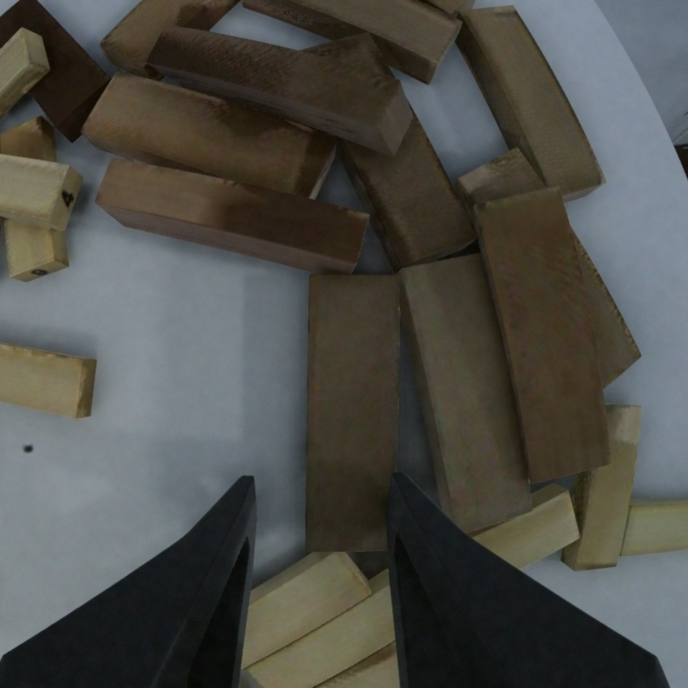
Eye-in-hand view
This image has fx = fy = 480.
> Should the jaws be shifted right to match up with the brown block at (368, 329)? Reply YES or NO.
YES.
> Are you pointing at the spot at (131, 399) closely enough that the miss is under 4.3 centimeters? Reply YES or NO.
NO.
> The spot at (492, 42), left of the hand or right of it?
right
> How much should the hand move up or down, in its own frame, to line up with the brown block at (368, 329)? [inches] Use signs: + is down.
-1.4
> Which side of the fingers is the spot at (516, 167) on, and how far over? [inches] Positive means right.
+2.1
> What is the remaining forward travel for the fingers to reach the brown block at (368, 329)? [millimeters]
21
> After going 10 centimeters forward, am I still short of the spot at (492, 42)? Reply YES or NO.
NO.
